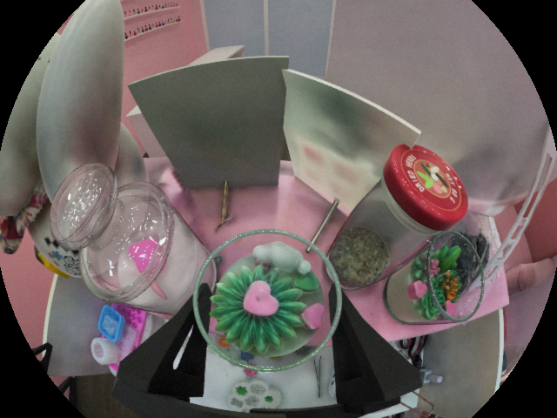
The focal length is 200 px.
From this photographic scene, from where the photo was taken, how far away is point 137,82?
107mm

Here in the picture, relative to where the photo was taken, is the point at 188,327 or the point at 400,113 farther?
the point at 400,113

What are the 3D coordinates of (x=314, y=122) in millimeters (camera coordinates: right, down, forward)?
(29, -70, 146)

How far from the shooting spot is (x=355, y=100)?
9.6 centimetres

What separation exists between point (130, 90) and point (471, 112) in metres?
0.308

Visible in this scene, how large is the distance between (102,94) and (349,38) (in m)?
0.186

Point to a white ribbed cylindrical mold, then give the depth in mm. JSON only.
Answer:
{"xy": [106, 348], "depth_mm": 222}

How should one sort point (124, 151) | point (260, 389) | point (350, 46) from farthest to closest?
1. point (260, 389)
2. point (124, 151)
3. point (350, 46)

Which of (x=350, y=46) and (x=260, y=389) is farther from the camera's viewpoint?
(x=260, y=389)

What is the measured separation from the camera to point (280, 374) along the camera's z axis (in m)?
0.340

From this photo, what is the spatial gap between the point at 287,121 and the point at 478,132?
21.0cm

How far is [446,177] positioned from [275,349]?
0.466ft

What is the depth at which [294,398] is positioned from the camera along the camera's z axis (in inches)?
11.93

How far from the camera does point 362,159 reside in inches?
5.35

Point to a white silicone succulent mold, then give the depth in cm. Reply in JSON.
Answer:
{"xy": [262, 387], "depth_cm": 30.7}

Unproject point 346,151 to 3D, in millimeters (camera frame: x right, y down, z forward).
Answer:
(54, -46, 143)

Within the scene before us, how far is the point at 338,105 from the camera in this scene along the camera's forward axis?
0.363 feet

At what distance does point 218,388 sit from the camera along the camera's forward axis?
311 millimetres

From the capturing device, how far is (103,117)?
9.8 cm
